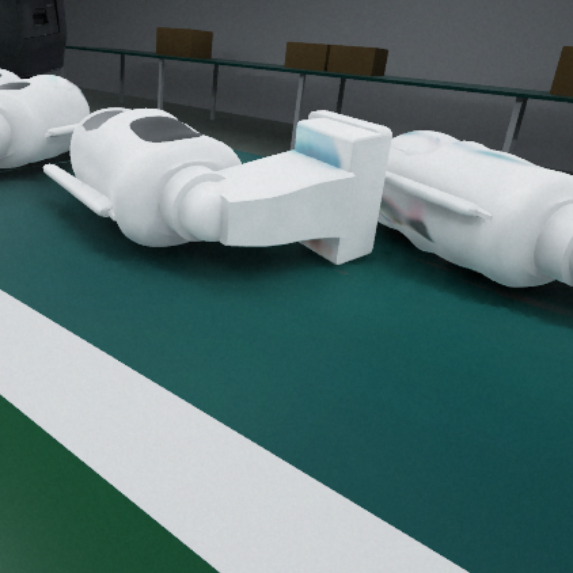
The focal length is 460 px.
What's the as-the-crow-flies distance from the spot at pixel <144, 144> to the spot at pixel <312, 260>? In inches, please. Round it.
Answer: 5 inches
What distance is the spot at pixel <312, 260> from the camera at? In inches, please. Round it.
Answer: 12 inches
Distance of the spot at pixel <50, 312> from the lens? In inches, please. Round it.
Answer: 8 inches
What distance is the spot at pixel <346, 561> from the camera at? In inches, please. Round it.
Answer: 5 inches
how far the spot at pixel <50, 312> from the spot at pixel <152, 505>
In inches, please. Round it.
Answer: 4 inches
Identify the one closer to the camera: the spot at pixel <380, 547> or the spot at pixel <144, 144>.
Answer: The spot at pixel <380, 547>
is the spot at pixel <505, 289> further away than 30 inches from cam
Answer: No
What is the distance between the camera and the spot at pixel <152, 505>? In inches, please. Round it.
Answer: 6 inches
